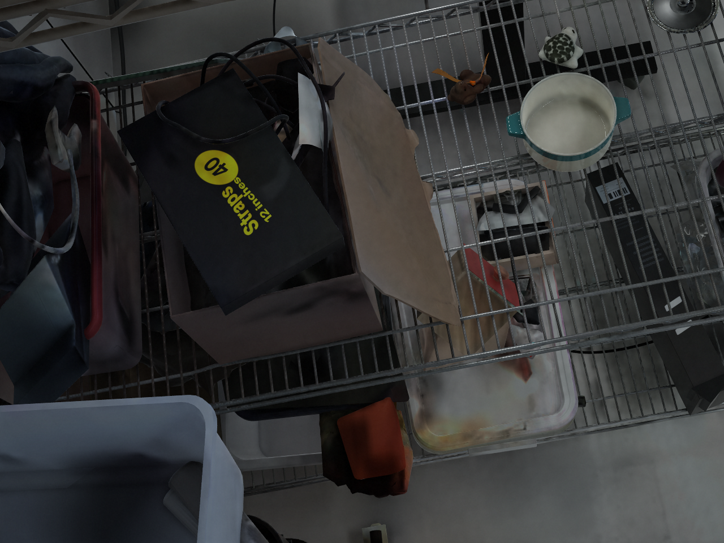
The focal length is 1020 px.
The camera is separated from point <57, 374> by 3.8 feet.
In camera coordinates, point <542, 257> has a depth of 4.4 feet.
The cream container at <579, 104> appears at a camera distance of 4.6 feet.
Measured from the camera, the flat black box at <255, 199> is 3.8 feet away.
When point <67, 267> and point <716, 259> are compared by camera distance, the farther is point <716, 259>.
From the viewpoint of this photo, point <441, 94> is 7.2 feet away.
A straight line from the flat black box at <255, 199> to the cream container at <579, 104> would be 1.7 feet long.
In camera coordinates, point <662, 541> has a depth of 6.1 feet.
